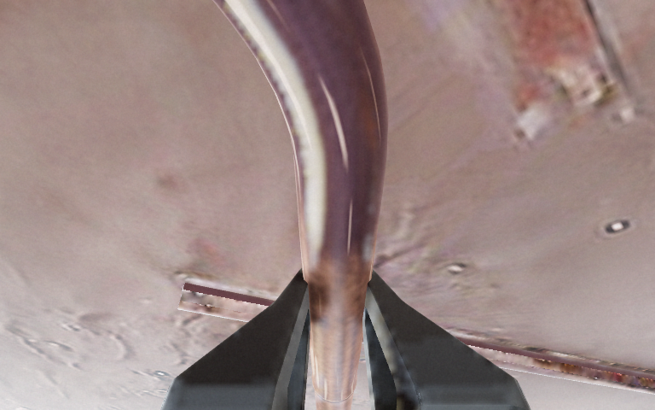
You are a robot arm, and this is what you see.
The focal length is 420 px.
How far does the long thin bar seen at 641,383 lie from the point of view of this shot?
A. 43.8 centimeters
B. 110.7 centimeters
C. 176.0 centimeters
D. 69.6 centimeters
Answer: A
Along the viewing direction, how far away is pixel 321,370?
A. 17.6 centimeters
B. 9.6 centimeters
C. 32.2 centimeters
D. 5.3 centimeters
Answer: A
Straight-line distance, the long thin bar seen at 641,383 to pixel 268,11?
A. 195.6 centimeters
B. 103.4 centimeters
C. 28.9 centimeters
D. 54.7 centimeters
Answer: D
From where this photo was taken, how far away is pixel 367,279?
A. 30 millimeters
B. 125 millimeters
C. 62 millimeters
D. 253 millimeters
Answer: B
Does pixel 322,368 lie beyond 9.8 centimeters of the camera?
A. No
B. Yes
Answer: B
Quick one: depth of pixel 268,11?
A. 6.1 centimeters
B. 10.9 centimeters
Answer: A
